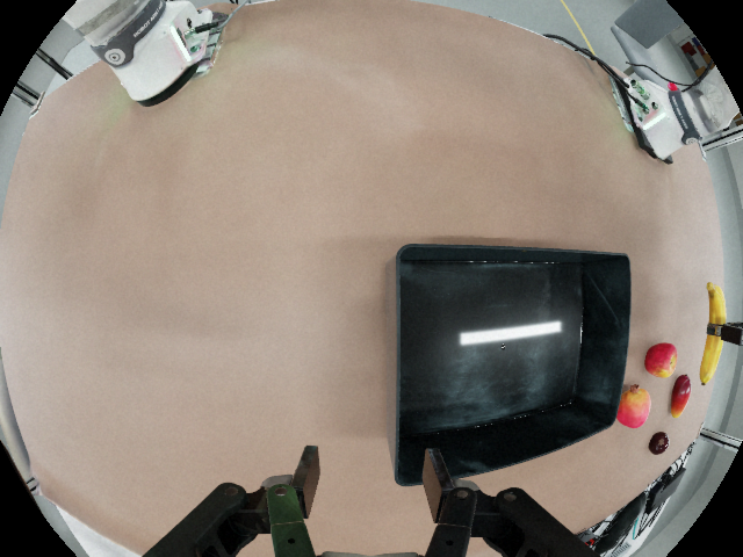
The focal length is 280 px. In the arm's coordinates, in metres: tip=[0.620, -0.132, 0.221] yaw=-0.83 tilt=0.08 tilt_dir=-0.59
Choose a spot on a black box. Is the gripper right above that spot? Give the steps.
Black box: at (499, 359)
Going straight down, the gripper lands at: (357, 363)
Gap right in the image ≈ 0.186 m
Gap up in the image ≈ -0.004 m
Image right, in the arm's axes = (cos(yaw), sin(yaw)) = (cos(-0.83), sin(-0.83)) = (0.675, -0.738)
Image up, in the arm's axes = (-sin(yaw), cos(yaw)) = (0.738, 0.675)
Move = gap right · image right + gap up · image up = 0.186 · (0.675, -0.738) + (-0.004) · (0.738, 0.675) = (0.123, -0.140) m
Target = tip + move = (0.620, -0.132) + (0.123, -0.140) = (0.743, -0.272) m
Length of the move = √(0.123² + (-0.140)²) = 0.186 m
Lined up (within 0.02 m)? 0.186 ≥ 0.02, so no
